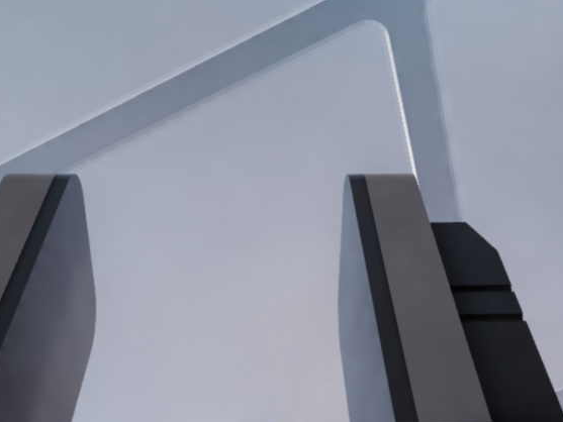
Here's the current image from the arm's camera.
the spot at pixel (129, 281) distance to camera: 180 millimeters
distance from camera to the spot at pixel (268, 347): 194 millimeters
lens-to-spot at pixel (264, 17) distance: 150 millimeters
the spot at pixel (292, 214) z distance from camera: 174 millimeters
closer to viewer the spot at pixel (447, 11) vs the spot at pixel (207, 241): the spot at pixel (447, 11)
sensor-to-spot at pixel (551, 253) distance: 184 millimeters
